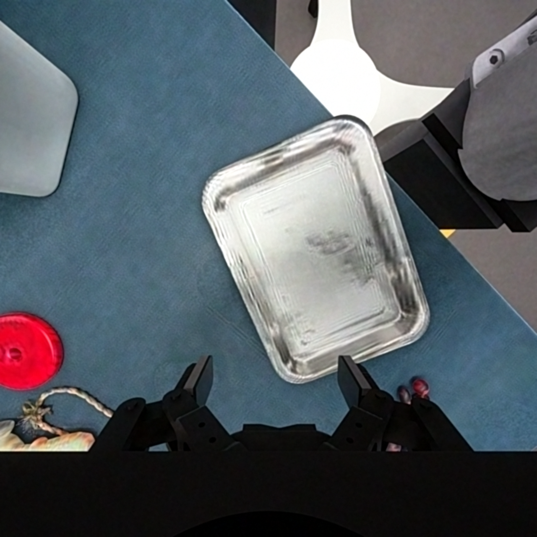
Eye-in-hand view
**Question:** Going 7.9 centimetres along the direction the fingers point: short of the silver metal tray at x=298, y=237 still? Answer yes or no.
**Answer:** yes

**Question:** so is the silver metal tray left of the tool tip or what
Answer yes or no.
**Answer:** no

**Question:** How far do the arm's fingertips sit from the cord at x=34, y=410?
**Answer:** Something like 34.7 centimetres.

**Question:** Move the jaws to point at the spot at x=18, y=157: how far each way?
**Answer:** About 23.1 centimetres left and 15.7 centimetres up.

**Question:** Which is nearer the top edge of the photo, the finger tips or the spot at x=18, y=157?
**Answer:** The spot at x=18, y=157 is nearer the top of the photo than the finger tips.

